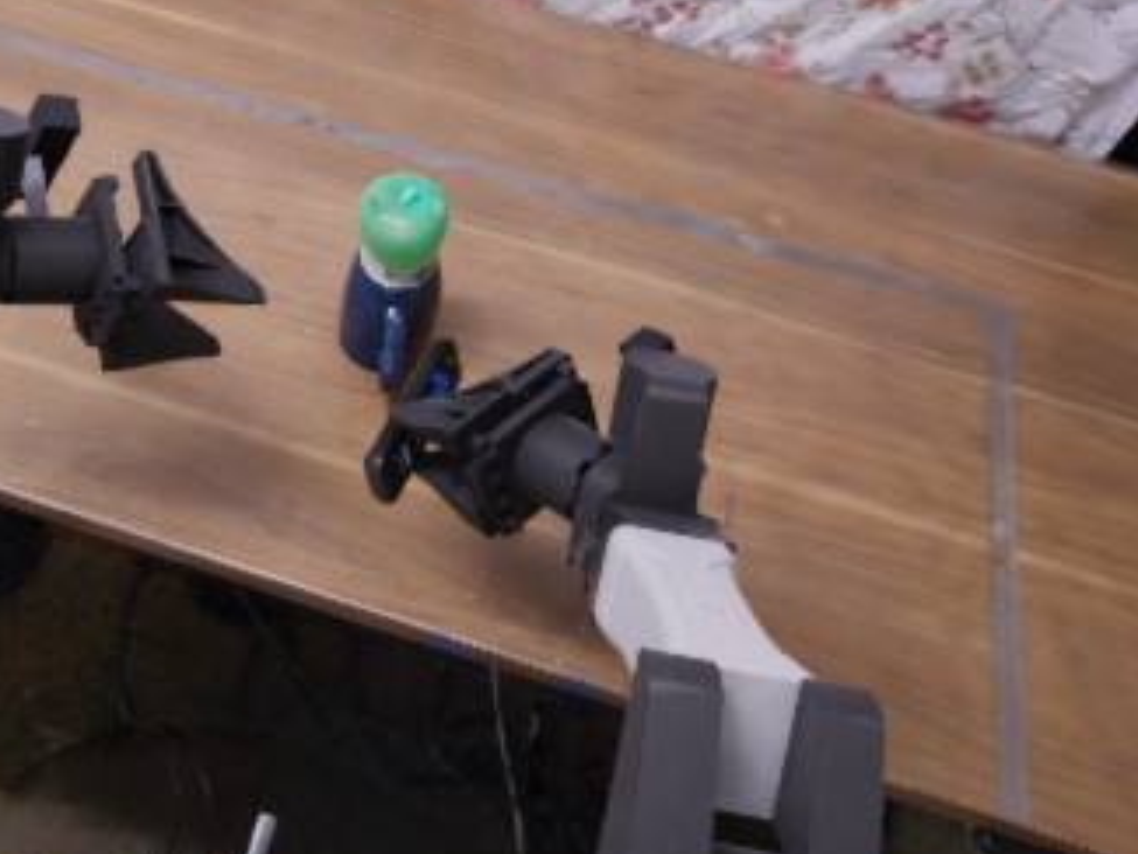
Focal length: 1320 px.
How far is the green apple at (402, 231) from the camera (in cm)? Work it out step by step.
Real span ~ 7.8 cm
Edges: (402, 171), (402, 273)
Span in the image = 273 - 171 = 102 px
Distance = focal length * real span / span in the image = 1320 * 7.8 / 102 = 100.9 cm
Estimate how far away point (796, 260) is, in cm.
125.3
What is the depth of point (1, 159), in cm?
77.0
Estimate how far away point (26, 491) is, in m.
1.002
